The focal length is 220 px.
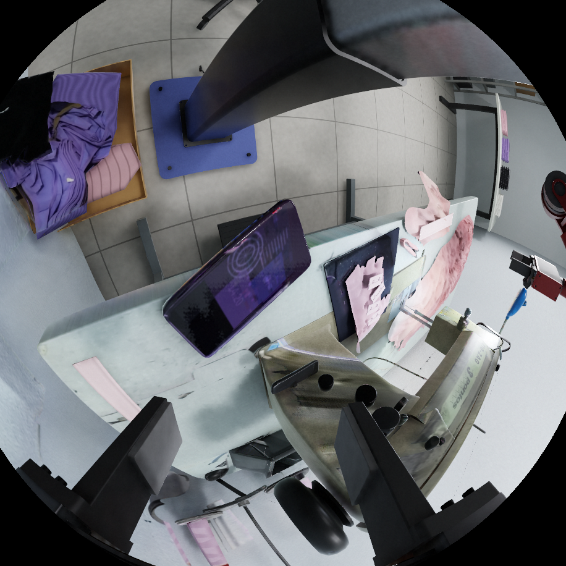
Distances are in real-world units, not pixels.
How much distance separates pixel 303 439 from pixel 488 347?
364mm

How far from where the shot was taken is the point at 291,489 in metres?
0.16

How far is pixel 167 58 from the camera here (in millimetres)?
455

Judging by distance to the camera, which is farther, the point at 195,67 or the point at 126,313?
the point at 195,67

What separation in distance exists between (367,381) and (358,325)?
0.12 meters

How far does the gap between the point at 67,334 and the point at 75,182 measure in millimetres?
483

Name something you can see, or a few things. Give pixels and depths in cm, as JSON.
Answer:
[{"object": "phone", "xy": [266, 248], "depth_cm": 20.0}, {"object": "sewing machine hand wheel", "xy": [329, 518], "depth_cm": 11.9}, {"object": "dark mat", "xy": [342, 302], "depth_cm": 31.8}]

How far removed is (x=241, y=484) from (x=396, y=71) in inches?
35.59

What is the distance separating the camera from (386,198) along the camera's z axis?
149.2 cm

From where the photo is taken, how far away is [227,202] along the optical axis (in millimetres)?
905

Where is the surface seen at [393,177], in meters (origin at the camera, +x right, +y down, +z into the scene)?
(0.874, -0.810, 1.450)

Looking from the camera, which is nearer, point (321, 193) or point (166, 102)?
point (166, 102)

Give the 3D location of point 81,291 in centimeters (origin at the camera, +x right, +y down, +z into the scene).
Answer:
(-69.8, 3.6, 54.6)

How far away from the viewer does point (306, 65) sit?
0.528ft

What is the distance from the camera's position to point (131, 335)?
0.558ft

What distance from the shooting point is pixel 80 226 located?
585mm

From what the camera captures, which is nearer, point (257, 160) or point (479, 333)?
point (479, 333)

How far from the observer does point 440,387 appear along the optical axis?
21.6 cm
